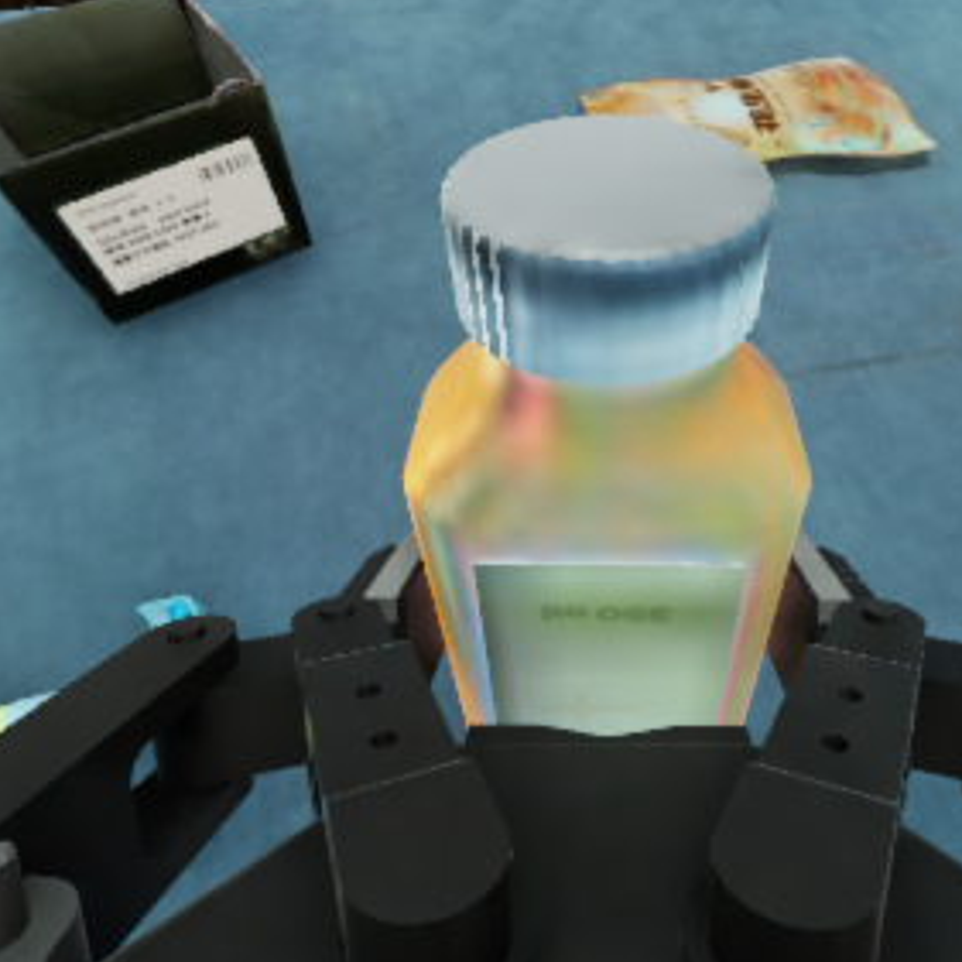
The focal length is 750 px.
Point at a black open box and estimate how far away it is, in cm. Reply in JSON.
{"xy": [196, 135], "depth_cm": 30.1}
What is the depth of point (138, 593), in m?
0.271
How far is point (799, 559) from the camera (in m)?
0.128
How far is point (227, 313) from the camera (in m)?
0.349
